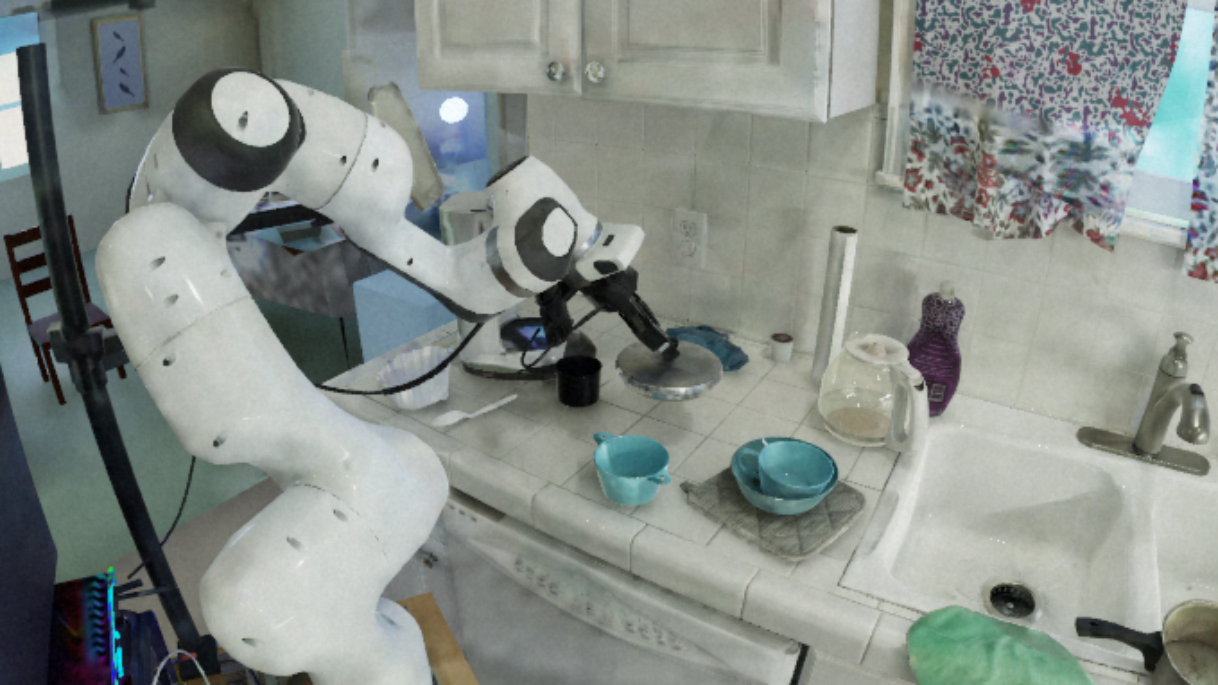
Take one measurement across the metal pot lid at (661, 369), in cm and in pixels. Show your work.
Physical size ~ 15.1 cm
Opposite edges: (617, 369), (722, 369)
Size in the image = 722 - 617 = 105 px
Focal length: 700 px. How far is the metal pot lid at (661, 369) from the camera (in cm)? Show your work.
Distance from the camera = focal length * physical size / size in the image = 700 * 15.1 / 105 = 100.7 cm
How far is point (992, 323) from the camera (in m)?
1.063
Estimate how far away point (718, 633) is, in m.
0.780
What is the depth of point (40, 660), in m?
0.468
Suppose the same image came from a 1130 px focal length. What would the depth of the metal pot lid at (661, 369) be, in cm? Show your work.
Distance from the camera = focal length * physical size / size in the image = 1130 * 15.1 / 105 = 162.5 cm
